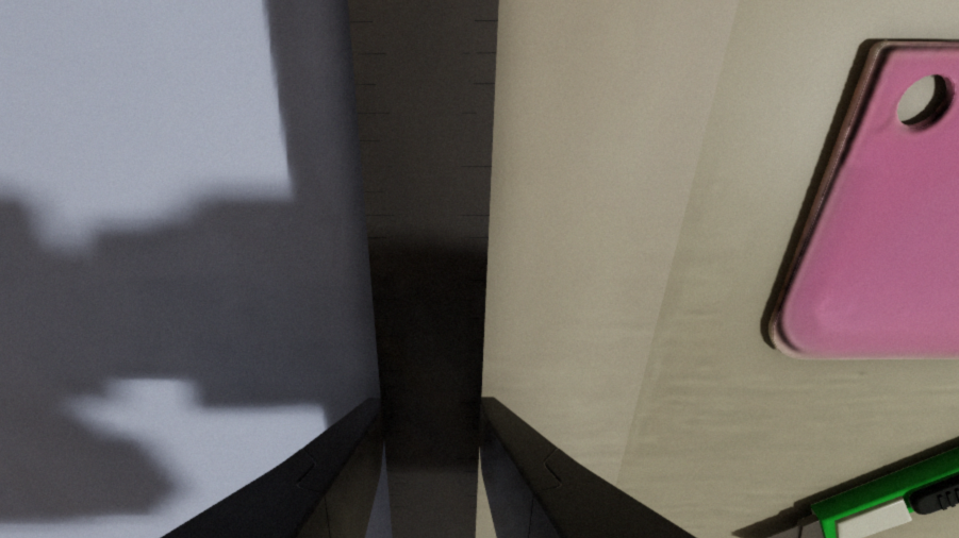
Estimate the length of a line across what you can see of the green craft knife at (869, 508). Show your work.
Actual span ~ 1.8 cm
Edge pixels: (860, 485), (878, 531)
Span in pixels = sqrt((878 - 860)**2 + (531 - 485)**2) = 49 px
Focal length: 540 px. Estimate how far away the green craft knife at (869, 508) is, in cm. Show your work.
Distance from the camera = focal length * actual span / span in pixels = 540 * 1.8 / 49 = 19.8 cm
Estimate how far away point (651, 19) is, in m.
0.114
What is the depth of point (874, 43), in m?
0.117
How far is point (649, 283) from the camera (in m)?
0.148
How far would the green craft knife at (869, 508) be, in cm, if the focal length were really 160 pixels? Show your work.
Distance from the camera = focal length * actual span / span in pixels = 160 * 1.8 / 49 = 5.9 cm
